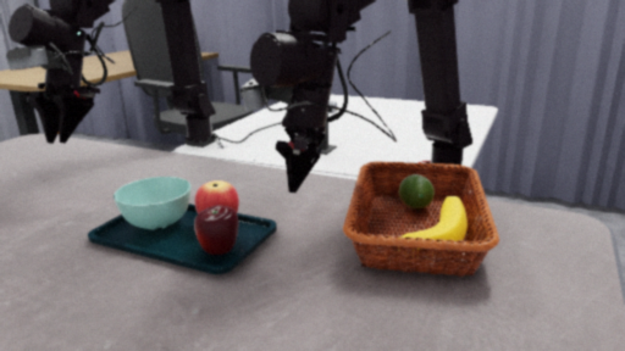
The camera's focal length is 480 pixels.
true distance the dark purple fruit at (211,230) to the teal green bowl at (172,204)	11.3 cm
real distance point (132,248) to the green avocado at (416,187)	44.7 cm
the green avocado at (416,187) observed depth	78.1 cm
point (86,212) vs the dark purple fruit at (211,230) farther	Point (86,212)
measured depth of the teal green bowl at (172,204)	74.5 cm
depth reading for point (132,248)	71.1 cm
